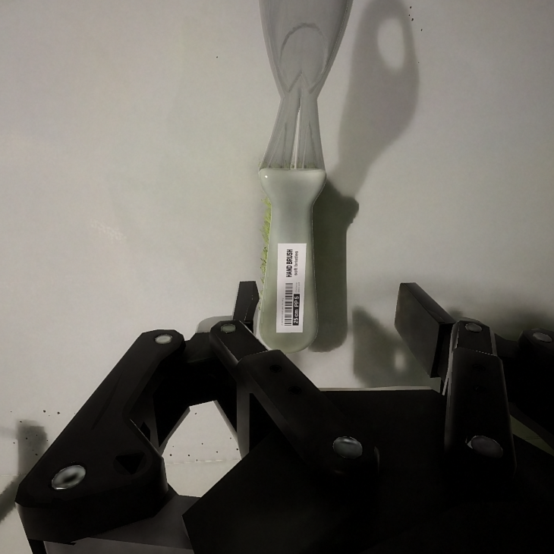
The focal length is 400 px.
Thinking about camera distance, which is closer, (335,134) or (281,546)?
(281,546)

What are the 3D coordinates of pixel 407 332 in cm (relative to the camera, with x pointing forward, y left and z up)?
(15.8, -5.2, -2.2)

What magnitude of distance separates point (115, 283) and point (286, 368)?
22.5cm

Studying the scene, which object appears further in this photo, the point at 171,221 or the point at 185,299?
the point at 185,299

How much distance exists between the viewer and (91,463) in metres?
0.073

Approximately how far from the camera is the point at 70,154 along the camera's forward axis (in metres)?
0.253

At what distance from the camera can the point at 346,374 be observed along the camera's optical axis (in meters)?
0.322

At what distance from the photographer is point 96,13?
0.227 metres

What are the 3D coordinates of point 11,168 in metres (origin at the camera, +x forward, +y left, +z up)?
(0.255, 0.170, 0.069)

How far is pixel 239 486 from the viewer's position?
0.074m

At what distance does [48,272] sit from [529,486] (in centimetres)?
29.6

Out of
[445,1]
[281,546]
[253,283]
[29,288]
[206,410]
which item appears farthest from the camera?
[206,410]

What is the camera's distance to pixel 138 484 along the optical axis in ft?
0.228

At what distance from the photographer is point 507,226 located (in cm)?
28.3

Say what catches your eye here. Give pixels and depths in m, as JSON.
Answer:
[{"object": "hand brush", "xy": [300, 39], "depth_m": 0.160}]

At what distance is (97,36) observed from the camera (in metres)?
0.231

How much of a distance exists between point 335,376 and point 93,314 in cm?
19.2

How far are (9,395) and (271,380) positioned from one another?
31.5 centimetres
